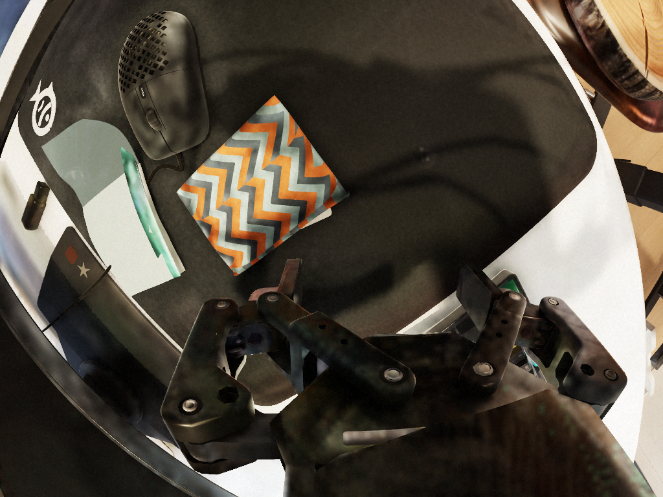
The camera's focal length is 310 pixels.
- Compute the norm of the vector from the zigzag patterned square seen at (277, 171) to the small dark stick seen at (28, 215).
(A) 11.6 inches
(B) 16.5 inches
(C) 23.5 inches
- (A) 11.6 inches
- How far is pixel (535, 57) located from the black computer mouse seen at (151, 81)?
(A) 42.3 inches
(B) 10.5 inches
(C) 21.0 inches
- (B) 10.5 inches
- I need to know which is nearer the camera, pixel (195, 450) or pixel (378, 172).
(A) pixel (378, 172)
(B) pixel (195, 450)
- (B) pixel (195, 450)
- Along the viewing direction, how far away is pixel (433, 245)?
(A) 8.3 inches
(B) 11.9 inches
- (A) 8.3 inches
